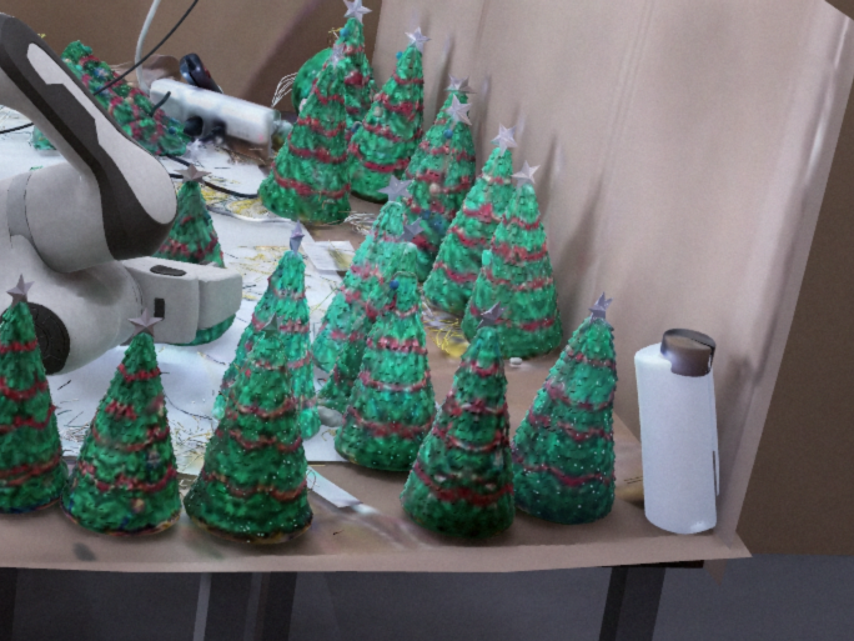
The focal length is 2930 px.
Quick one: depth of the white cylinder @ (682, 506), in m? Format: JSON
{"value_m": 2.57}
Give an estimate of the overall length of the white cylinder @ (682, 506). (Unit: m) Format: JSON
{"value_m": 0.18}
